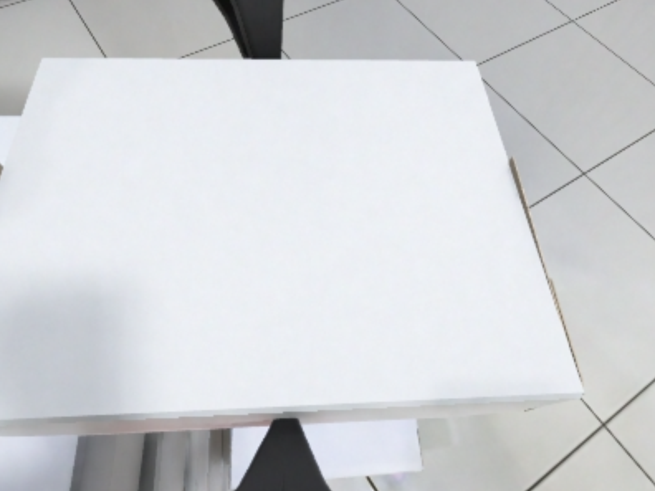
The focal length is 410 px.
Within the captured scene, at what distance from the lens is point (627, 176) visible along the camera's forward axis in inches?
39.76

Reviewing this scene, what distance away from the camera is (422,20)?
1.230 meters

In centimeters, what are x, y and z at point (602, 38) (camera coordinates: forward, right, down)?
(125.1, 78.3, -57.8)

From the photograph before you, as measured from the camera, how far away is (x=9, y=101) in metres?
0.974

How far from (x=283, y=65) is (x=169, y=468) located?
23.5 cm

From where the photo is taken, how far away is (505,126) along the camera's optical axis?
1057 millimetres

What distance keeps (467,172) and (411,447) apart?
0.249 meters

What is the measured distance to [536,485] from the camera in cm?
66.9

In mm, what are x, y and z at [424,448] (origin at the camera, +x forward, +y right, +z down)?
(681, 164, 350)

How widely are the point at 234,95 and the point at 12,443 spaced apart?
16.3 centimetres

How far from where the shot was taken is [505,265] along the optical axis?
0.342 feet

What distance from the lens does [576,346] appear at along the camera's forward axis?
0.793 m

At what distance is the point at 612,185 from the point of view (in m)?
0.992

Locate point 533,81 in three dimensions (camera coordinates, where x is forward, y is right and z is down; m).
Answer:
(1.142, 0.541, -0.422)

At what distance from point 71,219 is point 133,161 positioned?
22 millimetres

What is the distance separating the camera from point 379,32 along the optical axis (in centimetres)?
119.2
